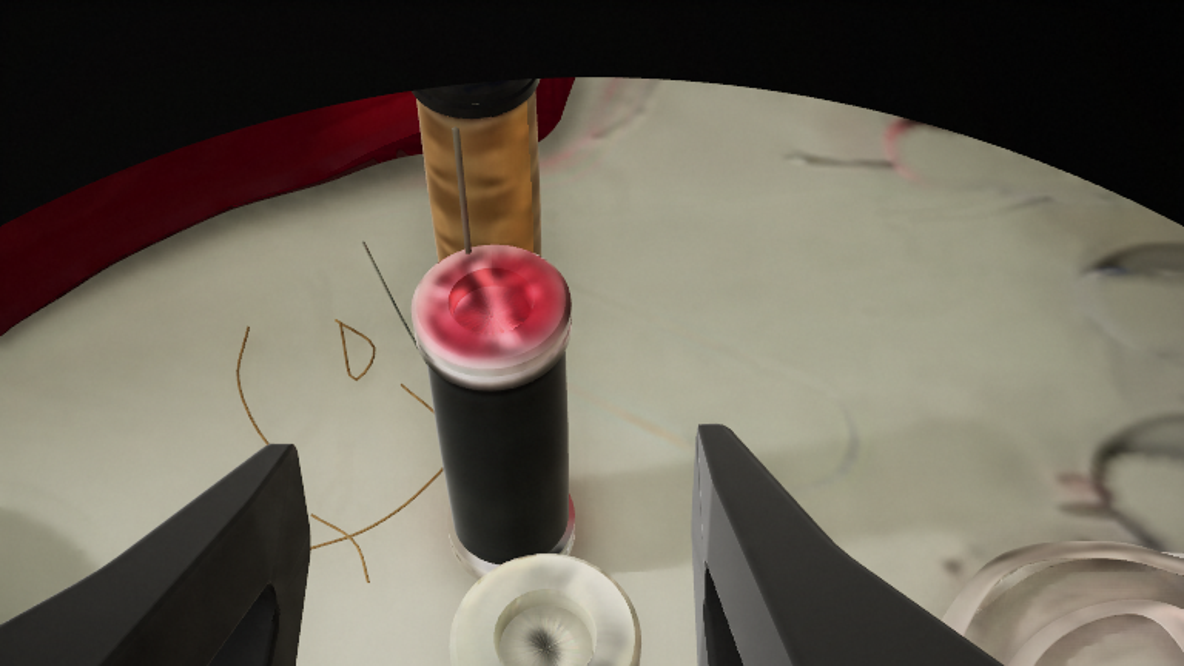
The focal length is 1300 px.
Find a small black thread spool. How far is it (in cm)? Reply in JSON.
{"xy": [501, 319], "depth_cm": 16.0}
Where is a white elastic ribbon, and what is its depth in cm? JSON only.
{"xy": [1039, 560], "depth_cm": 19.4}
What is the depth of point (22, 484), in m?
0.21
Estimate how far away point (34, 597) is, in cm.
19.6
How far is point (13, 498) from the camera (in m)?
0.21
